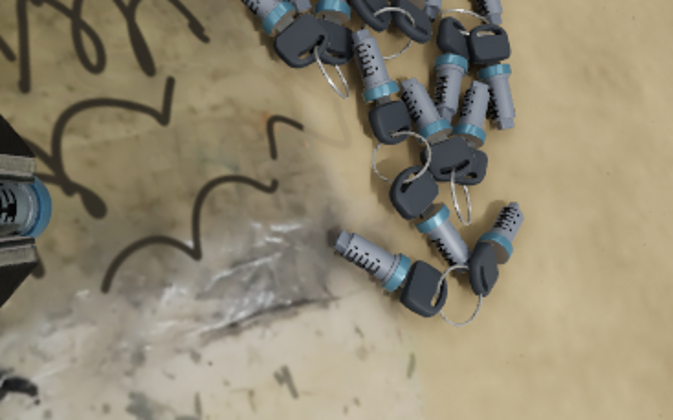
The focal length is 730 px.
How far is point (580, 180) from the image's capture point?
409 mm

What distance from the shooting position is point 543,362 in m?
0.361

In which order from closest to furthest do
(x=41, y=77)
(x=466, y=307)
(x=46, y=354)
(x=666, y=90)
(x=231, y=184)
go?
(x=46, y=354)
(x=41, y=77)
(x=231, y=184)
(x=466, y=307)
(x=666, y=90)

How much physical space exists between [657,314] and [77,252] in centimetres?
30.7

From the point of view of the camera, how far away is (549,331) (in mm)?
368

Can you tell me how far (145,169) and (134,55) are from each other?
0.167ft

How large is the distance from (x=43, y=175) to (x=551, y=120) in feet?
0.888

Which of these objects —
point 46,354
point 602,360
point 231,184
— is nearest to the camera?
point 46,354

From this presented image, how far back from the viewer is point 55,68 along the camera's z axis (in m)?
0.293

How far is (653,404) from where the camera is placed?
15.19 inches

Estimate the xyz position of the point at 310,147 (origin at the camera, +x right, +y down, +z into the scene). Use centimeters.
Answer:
(-1.2, -2.9, 33.6)

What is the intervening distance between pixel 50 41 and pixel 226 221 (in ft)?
0.332

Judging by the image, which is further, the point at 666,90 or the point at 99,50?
the point at 666,90

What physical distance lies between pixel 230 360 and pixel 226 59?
0.437ft

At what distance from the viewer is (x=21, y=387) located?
0.255m

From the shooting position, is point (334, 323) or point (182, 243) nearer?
point (182, 243)

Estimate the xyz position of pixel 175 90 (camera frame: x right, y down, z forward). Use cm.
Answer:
(-6.9, -5.1, 31.4)

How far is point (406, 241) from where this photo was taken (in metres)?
0.345

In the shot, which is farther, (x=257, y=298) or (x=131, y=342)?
(x=257, y=298)

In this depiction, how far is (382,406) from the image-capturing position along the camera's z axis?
0.315m

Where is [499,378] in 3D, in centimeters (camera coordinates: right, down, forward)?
(7.7, 8.0, 34.6)

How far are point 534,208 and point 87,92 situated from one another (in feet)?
0.754

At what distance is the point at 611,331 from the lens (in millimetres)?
387
